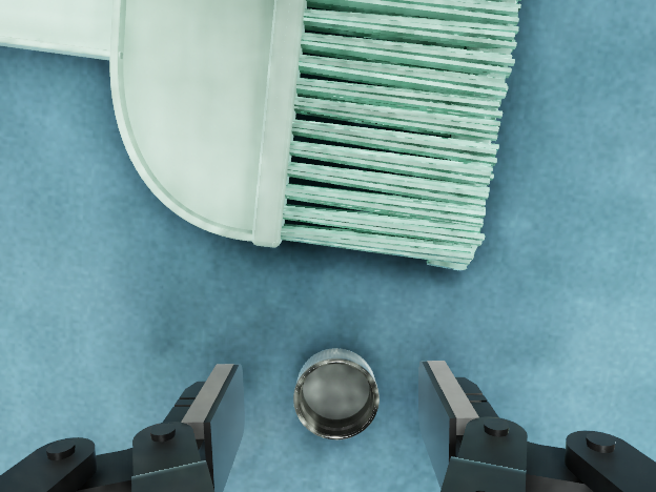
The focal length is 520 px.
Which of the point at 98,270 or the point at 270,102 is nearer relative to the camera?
the point at 270,102

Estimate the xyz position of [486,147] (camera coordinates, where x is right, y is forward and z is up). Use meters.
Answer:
(0.045, 0.147, 0.028)

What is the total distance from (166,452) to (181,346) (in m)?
0.070

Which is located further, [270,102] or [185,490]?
[270,102]

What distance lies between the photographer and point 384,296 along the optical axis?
0.165 metres

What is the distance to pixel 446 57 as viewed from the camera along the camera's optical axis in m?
0.142

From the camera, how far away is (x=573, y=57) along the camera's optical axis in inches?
6.01

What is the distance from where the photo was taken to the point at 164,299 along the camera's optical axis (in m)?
0.165

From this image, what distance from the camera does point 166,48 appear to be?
0.146m

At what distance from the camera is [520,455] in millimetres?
97

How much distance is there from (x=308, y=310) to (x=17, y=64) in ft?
0.379

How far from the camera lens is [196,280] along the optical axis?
0.164 meters

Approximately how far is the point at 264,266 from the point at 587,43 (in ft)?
0.386

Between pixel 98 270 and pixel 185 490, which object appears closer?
pixel 185 490

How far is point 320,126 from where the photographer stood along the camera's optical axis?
5.74 inches

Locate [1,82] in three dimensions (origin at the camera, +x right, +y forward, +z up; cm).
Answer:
(-9.9, 15.5, 4.9)

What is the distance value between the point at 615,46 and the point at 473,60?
1.82 inches

